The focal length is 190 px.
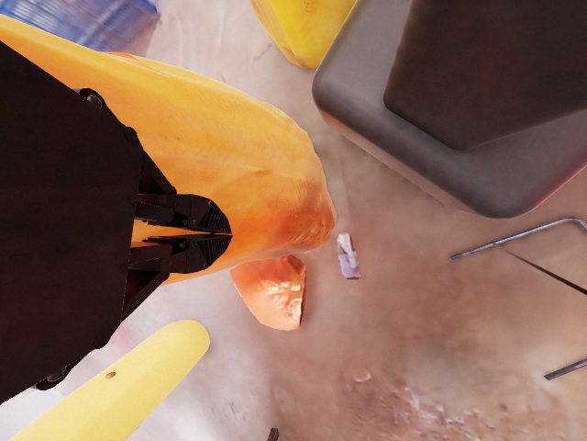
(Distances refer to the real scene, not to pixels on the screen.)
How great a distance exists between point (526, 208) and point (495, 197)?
0.151ft

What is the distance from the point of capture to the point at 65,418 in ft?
1.841

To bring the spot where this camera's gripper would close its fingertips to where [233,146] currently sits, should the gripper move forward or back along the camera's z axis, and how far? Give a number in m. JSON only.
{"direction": "forward", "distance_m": 0.027}

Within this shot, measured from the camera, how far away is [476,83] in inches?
7.02

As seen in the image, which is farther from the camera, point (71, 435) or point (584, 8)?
point (71, 435)

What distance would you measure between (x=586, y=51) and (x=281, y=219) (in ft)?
0.981

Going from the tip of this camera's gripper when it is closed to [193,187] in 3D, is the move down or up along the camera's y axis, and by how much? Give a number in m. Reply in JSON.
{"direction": "up", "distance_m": 0.041}

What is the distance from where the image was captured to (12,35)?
83mm

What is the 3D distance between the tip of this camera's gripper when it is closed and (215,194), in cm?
4.0

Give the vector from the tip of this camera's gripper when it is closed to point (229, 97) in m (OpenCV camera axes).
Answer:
(-0.011, -0.172, 0.064)

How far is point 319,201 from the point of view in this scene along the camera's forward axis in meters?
0.482

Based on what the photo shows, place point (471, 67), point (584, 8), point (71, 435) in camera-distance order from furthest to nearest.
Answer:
point (71, 435) > point (471, 67) > point (584, 8)

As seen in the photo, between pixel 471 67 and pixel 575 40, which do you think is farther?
pixel 471 67

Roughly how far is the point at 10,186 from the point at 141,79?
0.153m

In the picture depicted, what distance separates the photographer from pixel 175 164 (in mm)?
147

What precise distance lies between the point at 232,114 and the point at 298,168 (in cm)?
16.9

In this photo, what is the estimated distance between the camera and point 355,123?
0.378m

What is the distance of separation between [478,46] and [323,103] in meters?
0.278

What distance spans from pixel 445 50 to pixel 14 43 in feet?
0.931

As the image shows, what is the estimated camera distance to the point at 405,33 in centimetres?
18.8

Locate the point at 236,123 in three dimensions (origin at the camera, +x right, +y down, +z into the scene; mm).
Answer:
(-68, -114, 222)

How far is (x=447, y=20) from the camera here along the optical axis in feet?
0.480

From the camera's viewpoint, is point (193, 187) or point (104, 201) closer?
point (104, 201)

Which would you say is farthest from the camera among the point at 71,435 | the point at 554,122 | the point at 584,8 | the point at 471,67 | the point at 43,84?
the point at 71,435

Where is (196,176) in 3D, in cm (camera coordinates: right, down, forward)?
(-8.5, -3.8, 16.5)

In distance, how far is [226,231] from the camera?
0.552ft

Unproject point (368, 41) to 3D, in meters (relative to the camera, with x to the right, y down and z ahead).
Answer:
(0.131, -0.313, 0.331)
